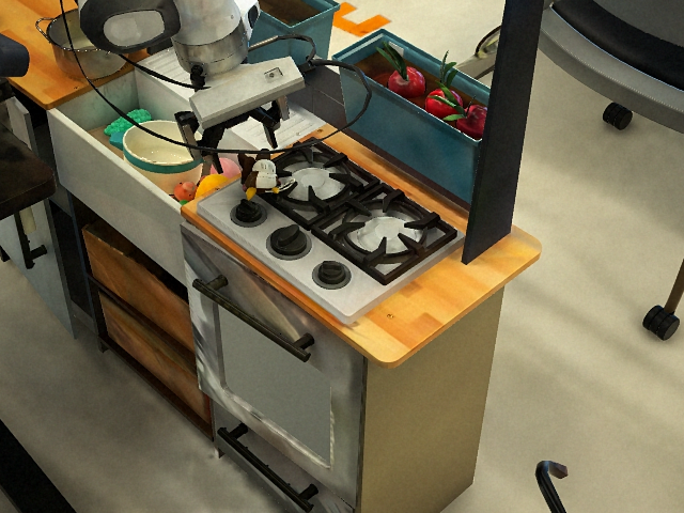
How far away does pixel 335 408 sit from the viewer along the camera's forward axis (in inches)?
58.48

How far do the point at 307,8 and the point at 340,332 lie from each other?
0.529 meters

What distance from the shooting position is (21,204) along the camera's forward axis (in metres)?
1.339

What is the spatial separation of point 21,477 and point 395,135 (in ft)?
2.846

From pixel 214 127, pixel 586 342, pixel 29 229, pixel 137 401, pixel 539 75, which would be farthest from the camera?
pixel 539 75

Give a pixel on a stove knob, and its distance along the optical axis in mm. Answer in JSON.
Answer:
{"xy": [289, 245], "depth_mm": 1426}

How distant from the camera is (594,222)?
2380mm

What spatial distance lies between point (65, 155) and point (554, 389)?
959 mm

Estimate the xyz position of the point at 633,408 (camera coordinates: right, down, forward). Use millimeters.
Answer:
(523, 273, 2010)

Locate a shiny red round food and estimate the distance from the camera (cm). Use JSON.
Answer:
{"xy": [414, 87], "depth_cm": 145.8}

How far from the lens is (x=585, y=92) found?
2.733 m

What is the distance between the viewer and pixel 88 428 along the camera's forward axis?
1.951m

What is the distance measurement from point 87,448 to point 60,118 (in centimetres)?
59.0

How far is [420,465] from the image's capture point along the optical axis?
1.674 m

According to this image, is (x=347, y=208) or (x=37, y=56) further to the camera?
(x=37, y=56)

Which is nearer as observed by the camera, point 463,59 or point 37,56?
point 37,56

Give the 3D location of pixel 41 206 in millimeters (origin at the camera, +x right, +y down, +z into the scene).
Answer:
(-494, -82, 1830)

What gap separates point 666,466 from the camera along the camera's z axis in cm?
191.9

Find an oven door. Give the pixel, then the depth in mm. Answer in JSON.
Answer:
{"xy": [237, 357], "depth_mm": 1624}

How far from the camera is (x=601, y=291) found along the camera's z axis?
2228 millimetres
